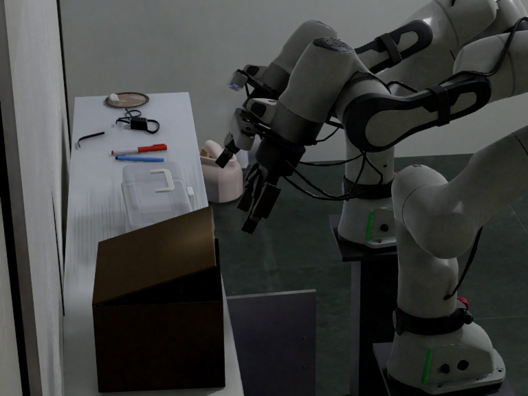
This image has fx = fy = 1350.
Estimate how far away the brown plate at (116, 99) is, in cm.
399.0
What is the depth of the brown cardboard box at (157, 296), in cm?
274.9
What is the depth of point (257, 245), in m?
4.19
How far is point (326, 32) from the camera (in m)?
2.79
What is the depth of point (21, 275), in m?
1.59
